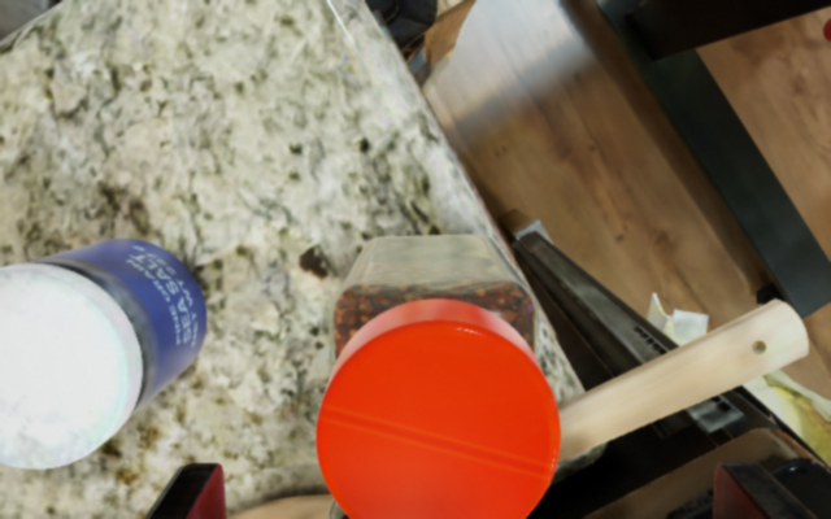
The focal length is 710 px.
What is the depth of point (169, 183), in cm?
29.7
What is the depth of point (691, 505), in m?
0.261
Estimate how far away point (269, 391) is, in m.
0.312
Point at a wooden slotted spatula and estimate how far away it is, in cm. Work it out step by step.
Location: (674, 383)
Endpoints: (662, 355), (687, 407)
Size in the image = sqrt((687 - 662)**2 + (407 - 355)**2) = 58 px
True size ~ 2.5 cm
Depth = focal length * true size / size in the image = 710 * 2.5 / 58 = 30.6 cm
